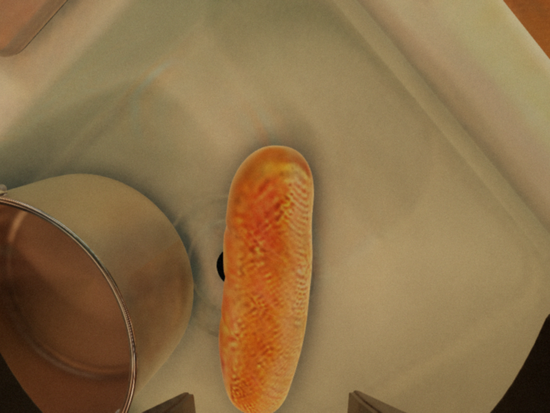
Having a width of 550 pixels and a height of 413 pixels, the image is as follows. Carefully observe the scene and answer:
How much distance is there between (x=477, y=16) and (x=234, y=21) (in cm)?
9.8

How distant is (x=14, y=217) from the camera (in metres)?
0.25

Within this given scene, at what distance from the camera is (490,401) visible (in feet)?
0.61

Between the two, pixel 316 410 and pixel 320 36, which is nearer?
pixel 320 36

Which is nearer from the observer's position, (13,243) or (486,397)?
(486,397)

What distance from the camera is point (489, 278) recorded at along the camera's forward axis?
0.22 metres

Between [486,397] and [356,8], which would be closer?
[356,8]

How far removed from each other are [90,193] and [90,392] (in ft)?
0.29

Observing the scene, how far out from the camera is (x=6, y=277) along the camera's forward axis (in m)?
0.26

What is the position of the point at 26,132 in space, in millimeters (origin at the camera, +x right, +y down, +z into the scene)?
(-83, -25, 195)

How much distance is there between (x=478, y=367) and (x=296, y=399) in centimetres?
7.6

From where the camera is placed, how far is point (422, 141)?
213mm

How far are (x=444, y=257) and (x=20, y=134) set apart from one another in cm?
15.5

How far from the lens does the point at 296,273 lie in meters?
0.21

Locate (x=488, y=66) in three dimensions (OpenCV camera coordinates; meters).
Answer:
(0.053, -0.035, 0.150)

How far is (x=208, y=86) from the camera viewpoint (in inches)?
8.86

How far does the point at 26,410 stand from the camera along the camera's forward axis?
0.197 feet
